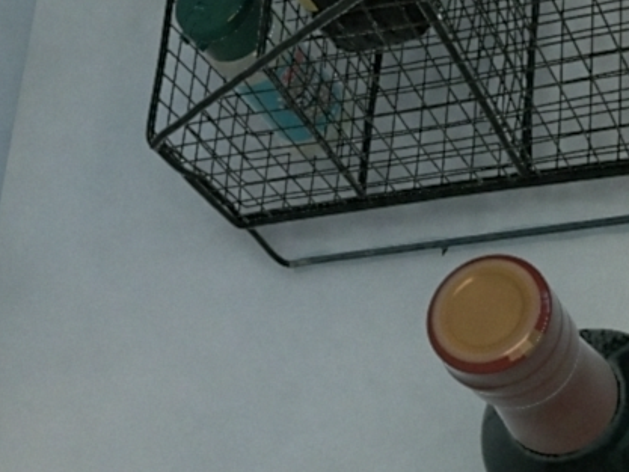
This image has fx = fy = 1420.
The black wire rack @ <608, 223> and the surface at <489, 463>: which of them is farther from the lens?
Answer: the black wire rack @ <608, 223>
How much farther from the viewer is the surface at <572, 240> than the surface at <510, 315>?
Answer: approx. 28.7 centimetres
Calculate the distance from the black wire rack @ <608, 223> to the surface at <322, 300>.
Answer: approx. 13.8 centimetres
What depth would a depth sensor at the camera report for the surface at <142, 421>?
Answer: approx. 68.1 centimetres
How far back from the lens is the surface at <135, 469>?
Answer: approx. 67.0 centimetres
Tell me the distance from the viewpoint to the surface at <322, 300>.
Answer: approx. 66.7 centimetres
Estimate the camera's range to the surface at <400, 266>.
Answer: approx. 65.7 centimetres
